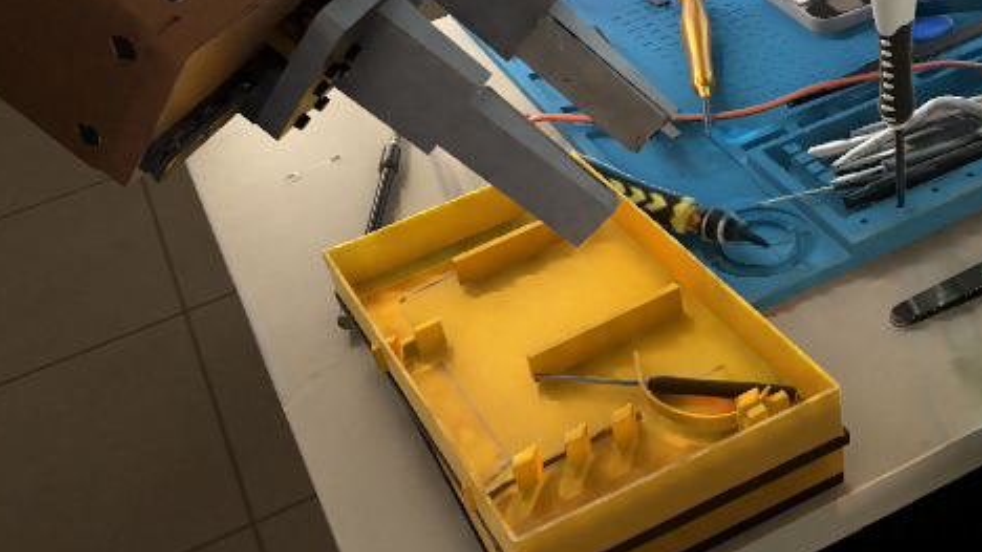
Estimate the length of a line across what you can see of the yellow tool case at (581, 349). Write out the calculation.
Actual size ≈ 9.9 cm
Opposite edges: (419, 429), (721, 281)
Size in the image = sqrt((721 - 419)^2 + (429 - 281)^2) = 336 px
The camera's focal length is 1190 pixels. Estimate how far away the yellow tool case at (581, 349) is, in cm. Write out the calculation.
Depth = focal length * actual size / size in the image = 1190 * 9.9 / 336 = 35.1 cm
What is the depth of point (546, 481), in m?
0.324
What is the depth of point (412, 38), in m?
0.250
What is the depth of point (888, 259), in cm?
41.6
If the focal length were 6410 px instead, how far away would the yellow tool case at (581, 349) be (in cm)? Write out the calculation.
Depth = focal length * actual size / size in the image = 6410 * 9.9 / 336 = 188.9 cm
